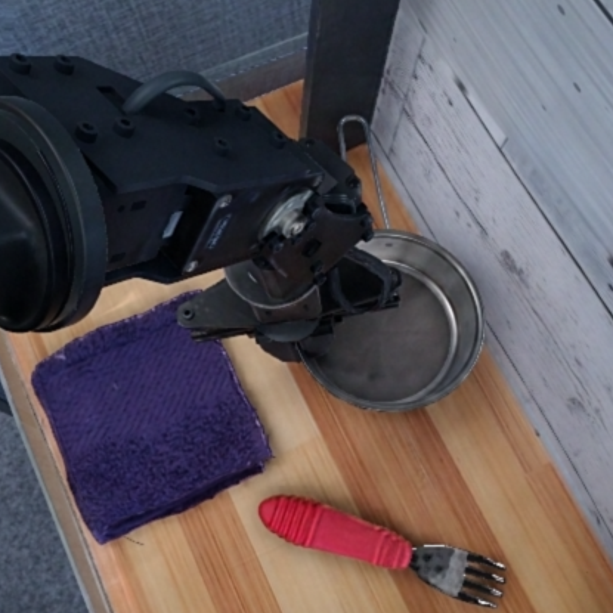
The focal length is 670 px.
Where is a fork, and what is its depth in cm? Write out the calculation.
Position in the image: (321, 529)
Edges: (258, 506), (464, 576)
Span in the image = √((464 - 258)² + (576 - 506)²) = 218 px
True span ≈ 11.6 cm
Depth = focal length × true span / span in the image = 670 × 11.6 / 218 = 35.7 cm
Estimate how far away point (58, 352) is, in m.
0.382
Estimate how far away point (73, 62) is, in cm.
15.7
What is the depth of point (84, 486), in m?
0.363
